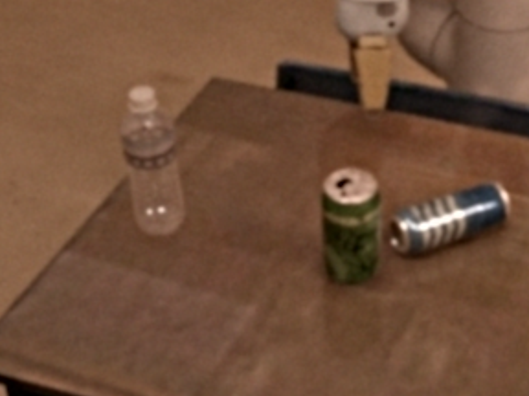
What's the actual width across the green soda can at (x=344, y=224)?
0.06 m.
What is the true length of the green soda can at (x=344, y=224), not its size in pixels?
0.13 m.
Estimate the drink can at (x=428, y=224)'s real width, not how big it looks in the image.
0.05 m.
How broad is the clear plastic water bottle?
0.06 m.
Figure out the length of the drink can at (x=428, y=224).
0.14 m.
